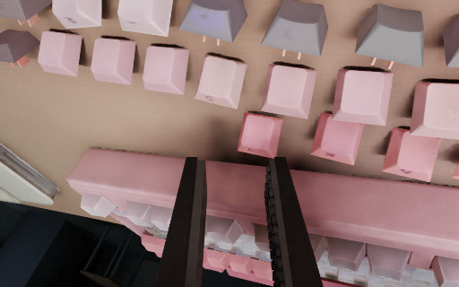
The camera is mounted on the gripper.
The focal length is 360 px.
**Question:** Determine whether point [56, 50] or point [273, 108] is closer to the gripper's fingertip.
**Answer:** closer: point [273, 108]

**Question:** Tell me the along-axis distance from the gripper's tips to point [163, 169]. (in centimetres)
**Answer:** 5.4cm more.

**Question:** Does point [163, 169] sit on the left-hand side of the gripper in this picture? Answer yes or no.
**Answer:** yes

